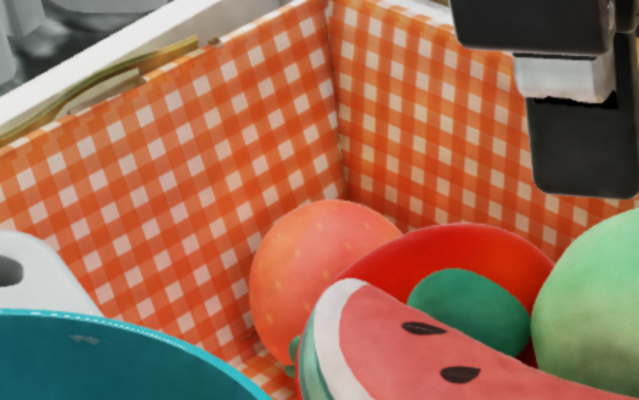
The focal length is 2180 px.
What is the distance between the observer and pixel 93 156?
62.8 centimetres

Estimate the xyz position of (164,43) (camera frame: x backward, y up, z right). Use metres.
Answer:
(-0.675, 0.048, -0.048)

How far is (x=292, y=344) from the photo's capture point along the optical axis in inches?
24.77

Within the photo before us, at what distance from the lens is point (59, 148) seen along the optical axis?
620 millimetres

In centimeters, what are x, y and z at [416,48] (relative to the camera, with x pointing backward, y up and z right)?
(-64.9, 4.5, 2.9)

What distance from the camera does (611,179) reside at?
1.375 ft

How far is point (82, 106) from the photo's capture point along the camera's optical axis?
62.6 cm

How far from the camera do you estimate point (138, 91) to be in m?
0.634

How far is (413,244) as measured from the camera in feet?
1.884

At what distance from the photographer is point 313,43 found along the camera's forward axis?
26.44 inches

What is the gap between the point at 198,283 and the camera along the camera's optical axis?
25.75 inches

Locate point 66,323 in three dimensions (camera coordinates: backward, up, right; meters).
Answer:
(-0.293, -0.016, -0.034)
